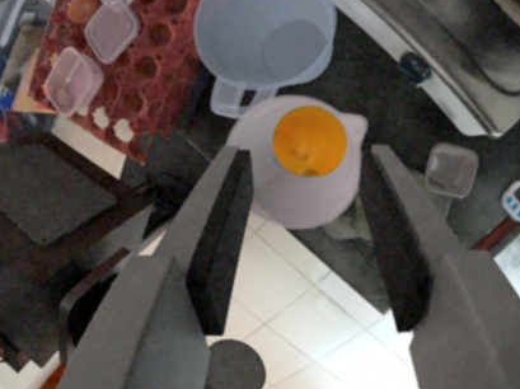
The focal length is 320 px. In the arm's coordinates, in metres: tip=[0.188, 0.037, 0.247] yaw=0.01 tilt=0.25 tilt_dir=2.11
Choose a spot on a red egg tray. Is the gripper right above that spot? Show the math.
Red egg tray: at (155, 15)
Going straight down, the gripper lands at: (334, 114)
Offset right in the picture ≈ -0.224 m
Offset up in the picture ≈ 0.139 m
Picture right, in the arm's axes = (cos(yaw), sin(yaw)) = (cos(0.01), sin(0.01)) = (1.000, 0.010)
Picture up, in the arm's axes = (-sin(yaw), cos(yaw)) = (-0.010, 1.000)
Move = offset right × picture right + offset up × picture up = -0.224 × (1.000, 0.010) + 0.139 × (-0.010, 1.000) = (-0.225, 0.137) m
New position = tip + move = (0.188, 0.037) + (-0.225, 0.137) = (-0.037, 0.174) m
Length of the move = √((-0.225)² + 0.137²) = 0.263 m
Lined up (within 0.02 m)? 0.263 ≥ 0.02, so no
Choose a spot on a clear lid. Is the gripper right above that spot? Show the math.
Clear lid: at (103, 24)
Going straight down, the gripper lands at: (334, 114)
Offset right in the picture ≈ -0.302 m
Offset up in the picture ≈ 0.144 m
Picture right, in the arm's axes = (cos(yaw), sin(yaw)) = (cos(0.01), sin(0.01)) = (1.000, 0.010)
Picture up, in the arm's axes = (-sin(yaw), cos(yaw)) = (-0.010, 1.000)
Move = offset right × picture right + offset up × picture up = -0.302 × (1.000, 0.010) + 0.144 × (-0.010, 1.000) = (-0.303, 0.141) m
New position = tip + move = (0.188, 0.037) + (-0.303, 0.141) = (-0.115, 0.178) m
Length of the move = √((-0.303)² + 0.141²) = 0.334 m
Lined up (within 0.02 m)? 0.334 ≥ 0.02, so no
